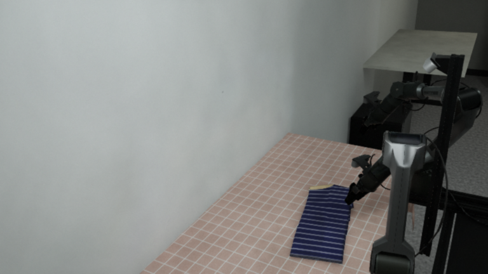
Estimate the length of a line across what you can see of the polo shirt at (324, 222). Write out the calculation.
True size: about 15.4 cm
Opposite edges: (301, 218), (348, 227)
Size in the image = sqrt((348 - 301)^2 + (227 - 218)^2) = 48 px
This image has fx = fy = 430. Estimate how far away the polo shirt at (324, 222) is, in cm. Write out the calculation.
Distance from the camera = focal length * true size / size in the image = 430 * 15.4 / 48 = 138.0 cm
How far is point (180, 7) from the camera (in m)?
1.199
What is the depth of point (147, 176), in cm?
119.4
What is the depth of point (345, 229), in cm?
136.6
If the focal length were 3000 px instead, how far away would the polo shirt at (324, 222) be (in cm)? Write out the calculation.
Distance from the camera = focal length * true size / size in the image = 3000 * 15.4 / 48 = 962.5 cm
